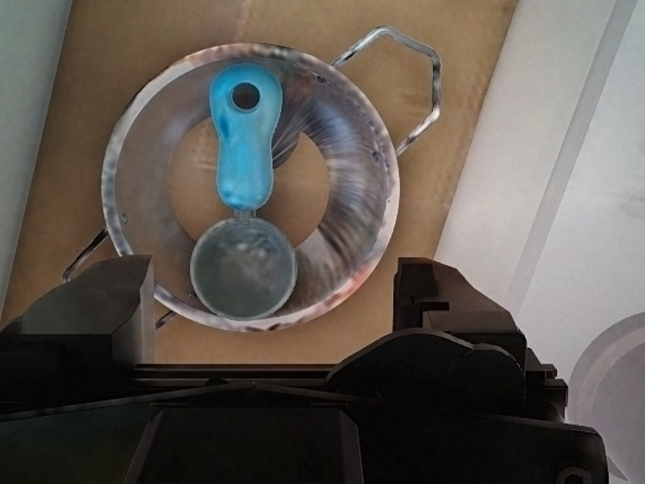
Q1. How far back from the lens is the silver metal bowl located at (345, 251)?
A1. Roughly 0.328 m from the viewpoint.

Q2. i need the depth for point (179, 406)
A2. Its depth is about 0.125 m.

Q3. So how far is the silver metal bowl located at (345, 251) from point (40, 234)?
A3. Just about 0.110 m.

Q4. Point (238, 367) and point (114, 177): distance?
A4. Looks like 0.163 m.

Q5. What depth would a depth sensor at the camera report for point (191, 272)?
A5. Looks like 0.309 m.

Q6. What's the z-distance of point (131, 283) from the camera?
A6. Depth: 0.167 m.

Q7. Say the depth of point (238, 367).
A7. About 0.152 m from the camera.

